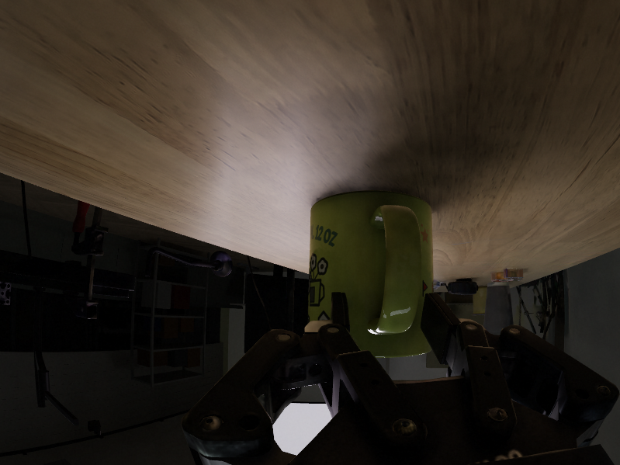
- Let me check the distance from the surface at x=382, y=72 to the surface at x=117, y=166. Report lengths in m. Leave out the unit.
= 0.148
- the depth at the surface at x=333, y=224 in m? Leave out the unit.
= 0.190
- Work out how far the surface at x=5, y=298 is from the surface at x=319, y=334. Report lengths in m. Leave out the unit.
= 0.444
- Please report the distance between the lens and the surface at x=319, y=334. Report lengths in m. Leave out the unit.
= 0.116
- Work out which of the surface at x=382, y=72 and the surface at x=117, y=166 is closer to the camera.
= surface at x=382, y=72
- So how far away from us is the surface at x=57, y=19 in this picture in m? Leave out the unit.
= 0.057
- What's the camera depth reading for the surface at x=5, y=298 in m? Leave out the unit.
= 0.284
